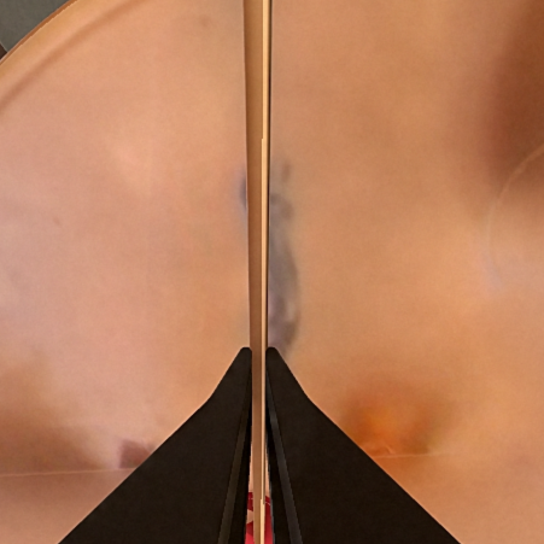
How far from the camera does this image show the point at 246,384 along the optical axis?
83 mm

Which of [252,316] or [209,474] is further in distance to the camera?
[252,316]

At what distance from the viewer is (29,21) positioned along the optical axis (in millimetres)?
370

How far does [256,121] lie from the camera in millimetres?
74

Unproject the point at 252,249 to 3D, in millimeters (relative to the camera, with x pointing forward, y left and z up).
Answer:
(89, 5, 6)

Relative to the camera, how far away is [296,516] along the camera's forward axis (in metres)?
0.05

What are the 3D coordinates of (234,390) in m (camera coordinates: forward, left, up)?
(0.080, 0.009, -0.025)

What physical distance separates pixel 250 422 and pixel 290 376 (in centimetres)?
2.2

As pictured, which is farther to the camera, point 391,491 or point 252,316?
point 252,316

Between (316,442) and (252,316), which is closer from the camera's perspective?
(316,442)

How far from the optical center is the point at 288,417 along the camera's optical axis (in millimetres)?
69

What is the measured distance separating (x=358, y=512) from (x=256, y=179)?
62 millimetres

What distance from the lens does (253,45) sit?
2.66 inches

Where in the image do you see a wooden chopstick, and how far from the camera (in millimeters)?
(253, 25), 66 millimeters

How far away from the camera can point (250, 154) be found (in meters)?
0.08

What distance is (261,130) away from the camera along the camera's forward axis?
2.97 inches

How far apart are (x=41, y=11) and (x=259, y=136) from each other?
0.47m
